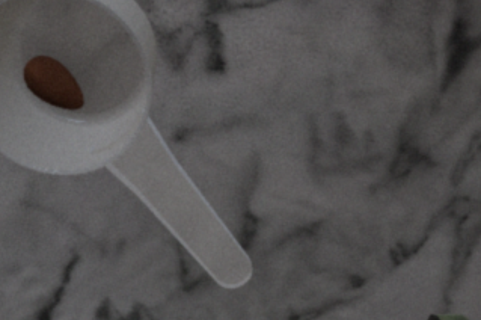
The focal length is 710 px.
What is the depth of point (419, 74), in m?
0.218
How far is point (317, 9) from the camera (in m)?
0.212
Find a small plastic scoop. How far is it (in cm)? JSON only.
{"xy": [103, 52], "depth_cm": 21.6}
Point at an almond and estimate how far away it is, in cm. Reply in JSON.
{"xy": [47, 77], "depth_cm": 21.0}
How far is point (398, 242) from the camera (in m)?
0.237
